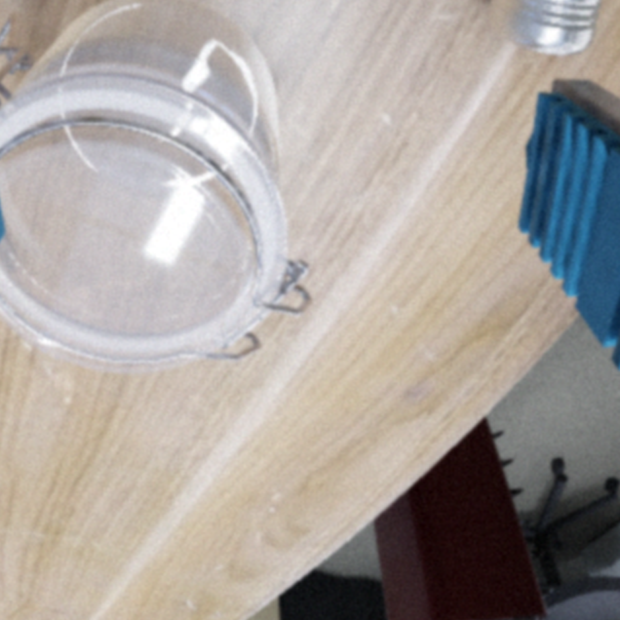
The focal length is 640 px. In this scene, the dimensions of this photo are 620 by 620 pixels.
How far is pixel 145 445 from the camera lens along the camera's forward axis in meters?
0.327

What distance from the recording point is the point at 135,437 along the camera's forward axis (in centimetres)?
32.2

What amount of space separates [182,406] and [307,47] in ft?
0.602

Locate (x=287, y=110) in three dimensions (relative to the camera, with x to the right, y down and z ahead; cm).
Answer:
(-0.7, -6.6, 20.6)

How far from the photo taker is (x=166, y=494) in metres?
0.361

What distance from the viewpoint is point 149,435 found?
321 mm

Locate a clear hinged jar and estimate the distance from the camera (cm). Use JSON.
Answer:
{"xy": [145, 277], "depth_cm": 13.7}

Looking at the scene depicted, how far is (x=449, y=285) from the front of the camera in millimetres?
265

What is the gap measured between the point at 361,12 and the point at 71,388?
0.710 ft

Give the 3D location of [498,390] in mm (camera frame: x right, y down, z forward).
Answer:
(94, 43, 317)

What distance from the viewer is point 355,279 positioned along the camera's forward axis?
0.258 m

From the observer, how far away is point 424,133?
0.707ft

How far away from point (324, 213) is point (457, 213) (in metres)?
0.051

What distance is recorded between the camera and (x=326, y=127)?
21.1cm
